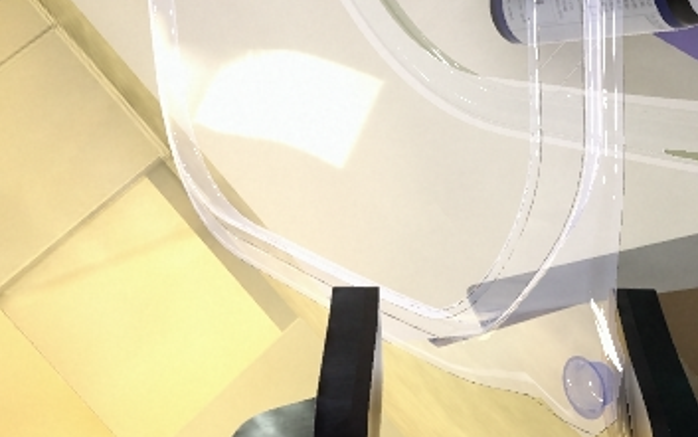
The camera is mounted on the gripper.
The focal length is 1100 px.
Input: Estimate depth: point [651, 305]. [inches] Round it. Just the number.
Output: 6
Input: camera to point [362, 289] distance pls
[inches] Round it. Just the number.
Output: 7
Input: Give me the depth of point [693, 301]. [inches] Round it. Just the number.
Output: 81
Input: From this vantage point, how far off is point [269, 426], in inches? Round it. Just the number.
Output: 6
Input: Does point [647, 424] lie beyond 9 in of the camera?
Output: No.
Input: Tell me the distance from the viewpoint to point [641, 236]. [inches] Round it. Just the number.
Output: 17
Input: I need to know if point [343, 394] is closer than 12 in to the camera.
Output: Yes.
